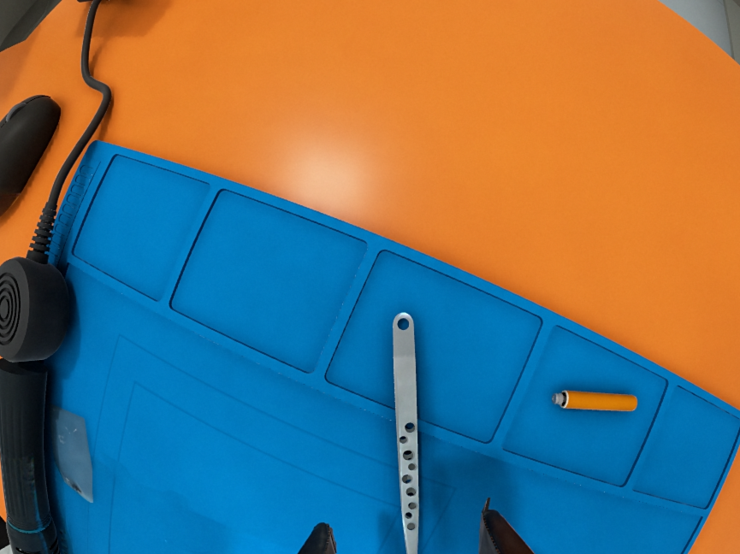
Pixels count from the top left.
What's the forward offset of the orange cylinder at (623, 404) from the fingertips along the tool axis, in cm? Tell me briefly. 6.4 cm along the approach axis.
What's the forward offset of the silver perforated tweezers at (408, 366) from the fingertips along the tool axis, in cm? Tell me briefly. 7.3 cm along the approach axis.
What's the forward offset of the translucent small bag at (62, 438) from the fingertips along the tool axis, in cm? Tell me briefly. 5.5 cm along the approach axis.
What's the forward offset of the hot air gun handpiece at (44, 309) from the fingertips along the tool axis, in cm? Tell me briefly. 6.3 cm along the approach axis.
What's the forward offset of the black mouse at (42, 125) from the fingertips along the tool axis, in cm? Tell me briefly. 12.5 cm along the approach axis.
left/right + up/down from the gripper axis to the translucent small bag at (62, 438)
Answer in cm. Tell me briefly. Shift 19.9 cm left and 2.9 cm down.
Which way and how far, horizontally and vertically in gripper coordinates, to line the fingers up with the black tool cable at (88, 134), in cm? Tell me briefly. Move the gripper 18.1 cm left and 13.5 cm up.
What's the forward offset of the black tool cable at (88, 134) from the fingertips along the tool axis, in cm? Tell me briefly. 11.9 cm along the approach axis.
